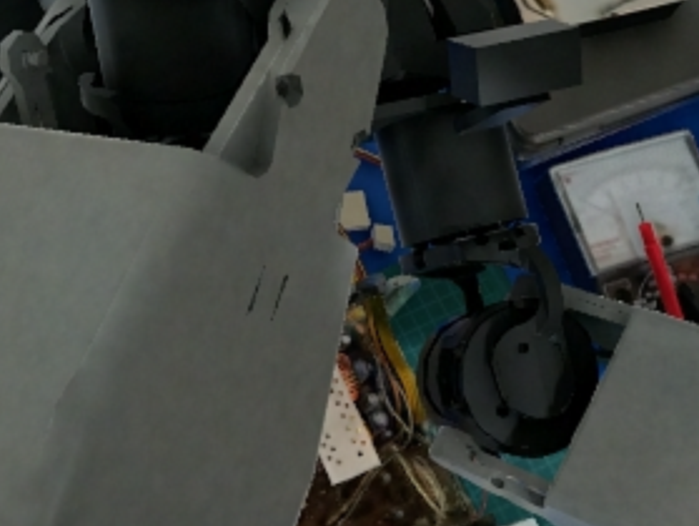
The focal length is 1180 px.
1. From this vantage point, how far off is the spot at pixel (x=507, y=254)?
about 498 millimetres
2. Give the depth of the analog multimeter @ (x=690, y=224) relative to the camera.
about 718 millimetres
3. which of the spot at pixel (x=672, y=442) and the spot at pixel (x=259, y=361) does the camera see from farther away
the spot at pixel (x=672, y=442)
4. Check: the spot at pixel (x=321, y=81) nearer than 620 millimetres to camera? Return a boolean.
true
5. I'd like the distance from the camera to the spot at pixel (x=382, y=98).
about 544 millimetres
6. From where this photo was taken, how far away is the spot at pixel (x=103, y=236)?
about 236 millimetres
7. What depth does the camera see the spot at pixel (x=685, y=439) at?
about 465 millimetres
